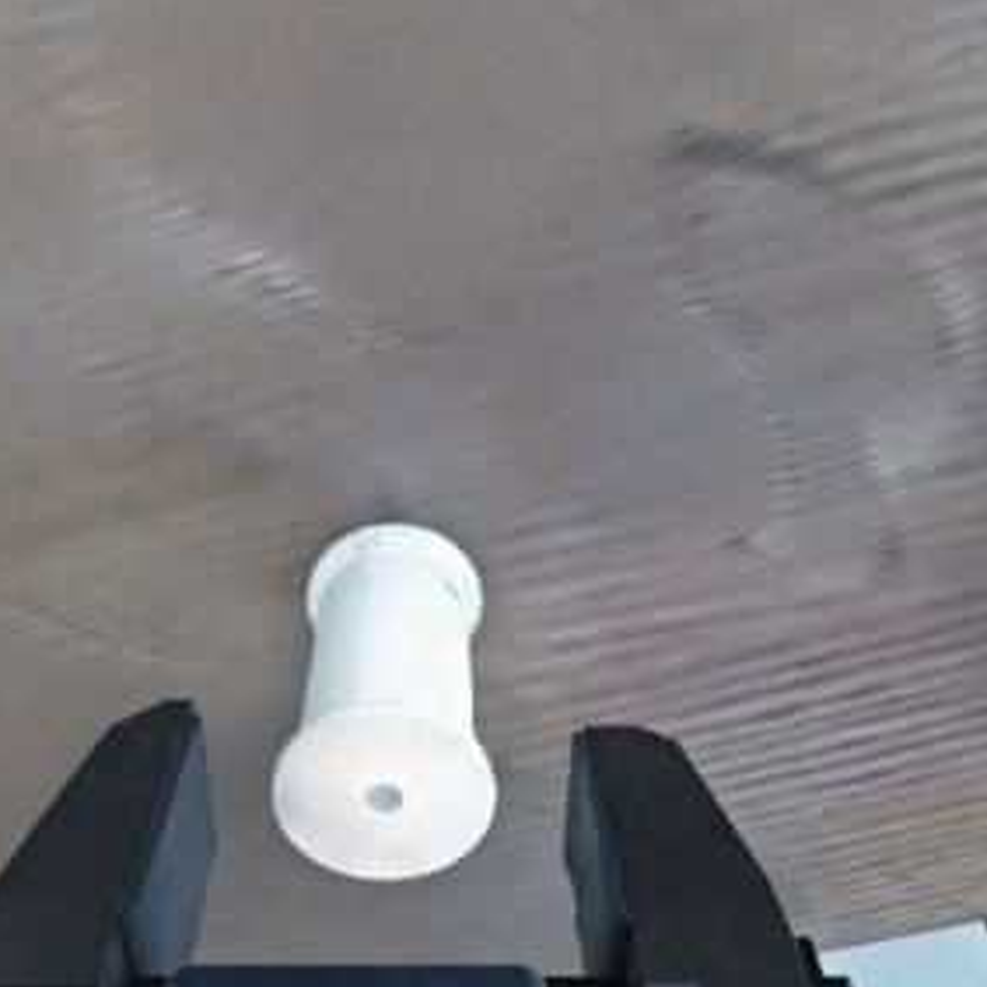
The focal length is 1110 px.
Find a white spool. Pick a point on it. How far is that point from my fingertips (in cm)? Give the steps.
Where the fingertips would meet: pixel (390, 773), depth ≈ 15.5 cm
White spool: pixel (407, 813), depth ≈ 15.2 cm
Forward = object depth - fingertip depth = 15.2 - 15.5 = -0.3 cm
Right of the fingertips ≈ 0.2 cm
Down from the fingertips ≈ 0.5 cm
Straight-line distance = √(forward² + right² + down²) = √((-0.3)² + 0.2² + 0.5²) = 0.6 cm
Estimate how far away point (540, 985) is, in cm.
8.3
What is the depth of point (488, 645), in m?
0.200
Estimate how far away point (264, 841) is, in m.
0.223
